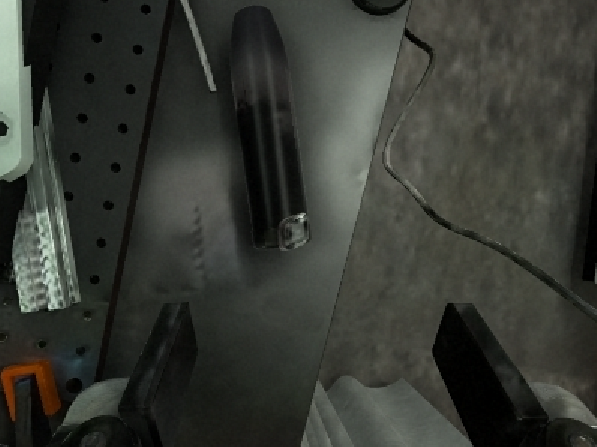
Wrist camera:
Edge to edge, the black cylinder spans 1.5 inches.
Judging from the image, the black cylinder is about 5.9 inches long.
The black cylinder appears at a camera distance of 9.2 inches.
